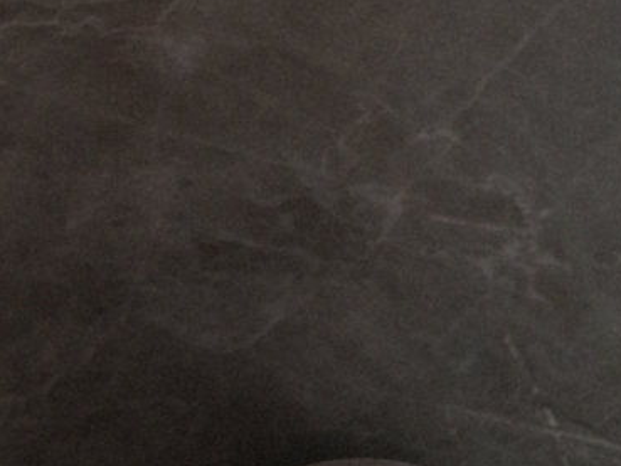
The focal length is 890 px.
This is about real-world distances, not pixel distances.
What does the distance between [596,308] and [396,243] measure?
4.7cm

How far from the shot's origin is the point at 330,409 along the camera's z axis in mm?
190

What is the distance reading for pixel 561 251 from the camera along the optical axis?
195 mm

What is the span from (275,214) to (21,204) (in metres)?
0.056

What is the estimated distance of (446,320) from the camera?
19.3 cm

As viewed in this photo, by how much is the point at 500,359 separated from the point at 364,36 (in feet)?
0.269

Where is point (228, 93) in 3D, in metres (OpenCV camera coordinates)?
(-0.019, -0.033, 0.208)

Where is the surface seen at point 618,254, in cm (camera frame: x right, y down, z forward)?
(6.9, 0.5, 19.5)

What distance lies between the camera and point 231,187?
0.664ft

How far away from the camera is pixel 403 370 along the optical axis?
0.191 metres

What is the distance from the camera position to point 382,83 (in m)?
0.207

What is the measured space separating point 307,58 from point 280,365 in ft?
0.236

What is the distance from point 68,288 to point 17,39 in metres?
0.062

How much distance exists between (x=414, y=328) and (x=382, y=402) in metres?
0.017

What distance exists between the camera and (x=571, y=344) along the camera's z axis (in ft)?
0.625

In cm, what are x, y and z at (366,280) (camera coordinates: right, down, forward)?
(1.2, 1.0, 19.6)

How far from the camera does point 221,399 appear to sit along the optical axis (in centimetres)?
19.1

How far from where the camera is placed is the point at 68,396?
0.193 m
